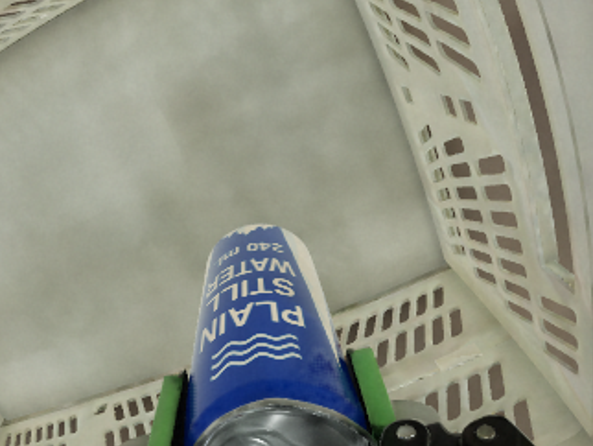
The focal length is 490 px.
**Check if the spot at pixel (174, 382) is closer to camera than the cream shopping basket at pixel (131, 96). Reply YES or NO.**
YES

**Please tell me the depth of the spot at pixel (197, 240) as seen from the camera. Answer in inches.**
11.3 in

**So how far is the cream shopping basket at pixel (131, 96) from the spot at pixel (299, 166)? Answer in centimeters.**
10.3 cm

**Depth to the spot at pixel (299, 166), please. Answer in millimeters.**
278 mm

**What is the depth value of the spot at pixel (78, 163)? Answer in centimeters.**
26.4 cm

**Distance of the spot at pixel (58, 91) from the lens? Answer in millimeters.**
248 mm

